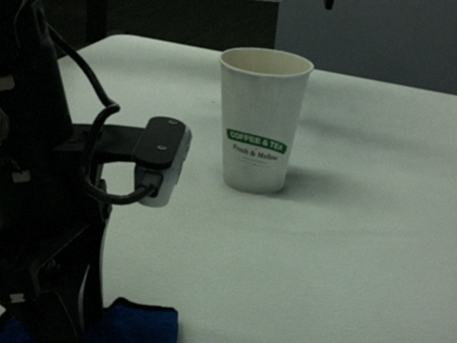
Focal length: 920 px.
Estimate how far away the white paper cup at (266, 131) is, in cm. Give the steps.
Physical size ≈ 13.6 cm
Opposite edges: (266, 49), (266, 193)
Size in pixels = 193 - 49 = 144 px
Depth = focal length · physical size / size in pixels = 920 · 13.6 / 144 = 86.9 cm
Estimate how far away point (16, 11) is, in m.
0.46
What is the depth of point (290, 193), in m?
0.85
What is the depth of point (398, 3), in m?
1.42
